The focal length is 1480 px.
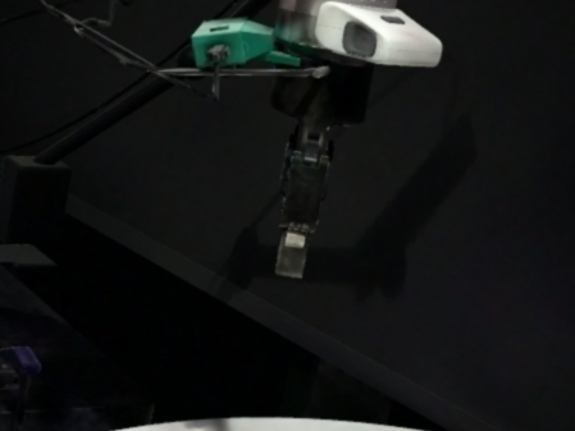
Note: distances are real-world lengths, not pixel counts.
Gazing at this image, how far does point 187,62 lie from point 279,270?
0.838 meters

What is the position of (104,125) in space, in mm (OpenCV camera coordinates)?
(-244, -120, 1968)

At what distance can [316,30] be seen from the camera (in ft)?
3.571

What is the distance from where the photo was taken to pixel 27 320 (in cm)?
155.1

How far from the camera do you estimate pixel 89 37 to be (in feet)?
3.534

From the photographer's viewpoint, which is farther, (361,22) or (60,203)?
(60,203)

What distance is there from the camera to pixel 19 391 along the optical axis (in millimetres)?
1308

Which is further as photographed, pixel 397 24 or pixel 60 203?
pixel 60 203

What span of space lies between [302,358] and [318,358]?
0.032 metres

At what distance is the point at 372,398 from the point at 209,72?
122.0 centimetres

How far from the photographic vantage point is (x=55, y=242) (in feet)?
6.620

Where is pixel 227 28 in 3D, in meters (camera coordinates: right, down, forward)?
(-0.044, -0.137, 1.080)

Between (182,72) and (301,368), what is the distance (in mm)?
1115

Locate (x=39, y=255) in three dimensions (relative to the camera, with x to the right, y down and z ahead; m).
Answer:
(-0.314, 0.050, 1.863)

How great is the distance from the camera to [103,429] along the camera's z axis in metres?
1.380

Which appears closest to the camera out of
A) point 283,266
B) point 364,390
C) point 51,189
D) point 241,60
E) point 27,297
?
point 241,60

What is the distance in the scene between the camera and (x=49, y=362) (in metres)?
1.450

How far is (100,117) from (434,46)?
951 mm

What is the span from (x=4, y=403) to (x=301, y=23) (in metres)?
0.474

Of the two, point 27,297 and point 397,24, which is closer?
point 397,24

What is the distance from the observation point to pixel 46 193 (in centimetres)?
198.4

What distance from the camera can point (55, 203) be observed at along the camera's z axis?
6.552 ft

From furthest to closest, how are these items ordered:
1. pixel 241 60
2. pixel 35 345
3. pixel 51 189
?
pixel 51 189, pixel 35 345, pixel 241 60
